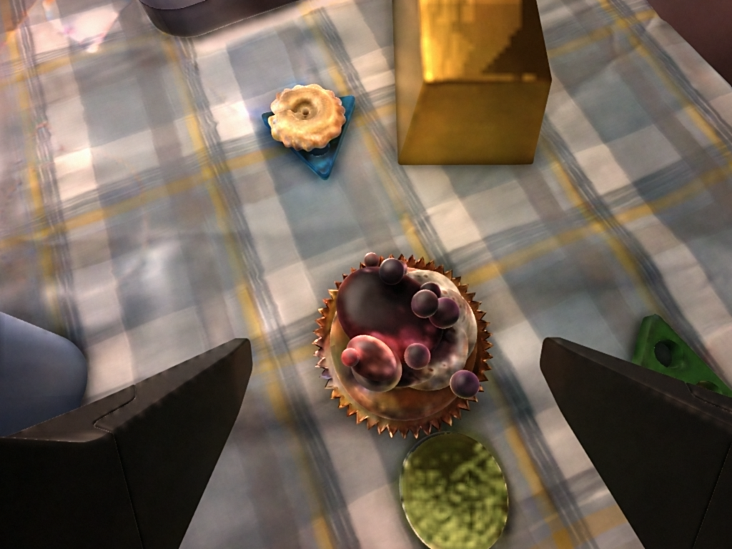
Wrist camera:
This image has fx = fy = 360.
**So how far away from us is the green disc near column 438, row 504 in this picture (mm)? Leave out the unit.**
145

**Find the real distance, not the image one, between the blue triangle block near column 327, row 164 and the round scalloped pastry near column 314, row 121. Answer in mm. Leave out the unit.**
22

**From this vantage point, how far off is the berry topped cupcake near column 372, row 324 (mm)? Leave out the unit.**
111

